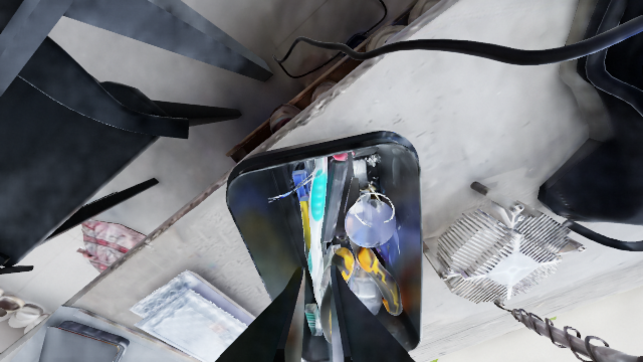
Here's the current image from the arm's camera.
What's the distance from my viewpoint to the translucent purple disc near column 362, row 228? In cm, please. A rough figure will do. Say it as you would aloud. fifteen centimetres
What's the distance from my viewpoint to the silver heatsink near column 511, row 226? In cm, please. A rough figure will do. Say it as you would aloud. fourteen centimetres
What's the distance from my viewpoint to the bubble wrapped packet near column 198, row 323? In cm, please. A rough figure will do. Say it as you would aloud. nineteen centimetres
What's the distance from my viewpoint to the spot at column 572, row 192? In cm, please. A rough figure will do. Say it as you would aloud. fifteen centimetres
